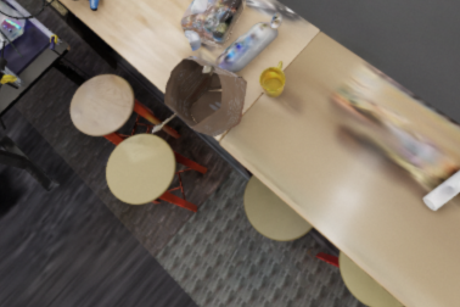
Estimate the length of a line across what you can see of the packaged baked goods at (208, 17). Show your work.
Physical span: about 19.1 cm
Edge pixels: (188, 7), (232, 30)
Span in pixels = sqrt((232 - 188)^2 + (30 - 7)^2) = 50 px
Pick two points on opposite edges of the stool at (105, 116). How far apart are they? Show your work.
Physical span: about 30.0 cm
Edge pixels: (86, 133), (133, 93)
Span in pixels = sqrt((133 - 86)^2 + (133 - 93)^2) = 62 px
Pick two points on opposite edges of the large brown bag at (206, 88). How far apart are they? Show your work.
Physical span: about 18.2 cm
Edge pixels: (195, 130), (214, 64)
Span in pixels = sqrt((214 - 195)^2 + (130 - 64)^2) = 69 px
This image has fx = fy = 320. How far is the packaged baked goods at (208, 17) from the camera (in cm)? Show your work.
Depth = focal length * physical span / span in pixels = 320 * 19.1 / 50 = 122.2 cm
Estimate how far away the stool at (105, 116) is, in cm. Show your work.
Depth = focal length * physical span / span in pixels = 320 * 30.0 / 62 = 154.8 cm
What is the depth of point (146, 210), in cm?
208.8
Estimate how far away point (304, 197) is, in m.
1.08
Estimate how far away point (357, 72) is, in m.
1.20
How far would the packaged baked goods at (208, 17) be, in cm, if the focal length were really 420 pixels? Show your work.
Depth = focal length * physical span / span in pixels = 420 * 19.1 / 50 = 160.4 cm
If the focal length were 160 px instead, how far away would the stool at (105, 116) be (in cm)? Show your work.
Depth = focal length * physical span / span in pixels = 160 * 30.0 / 62 = 77.4 cm
